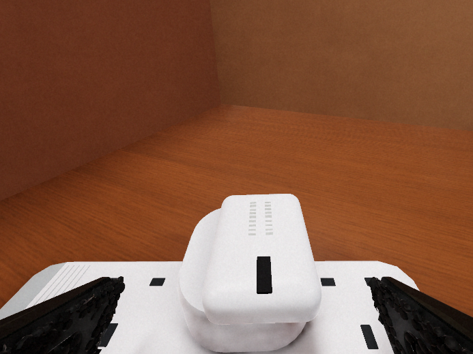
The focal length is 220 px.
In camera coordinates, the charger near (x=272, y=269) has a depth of 7.6 centimeters.
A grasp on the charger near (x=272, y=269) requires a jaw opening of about 5.2 centimeters.
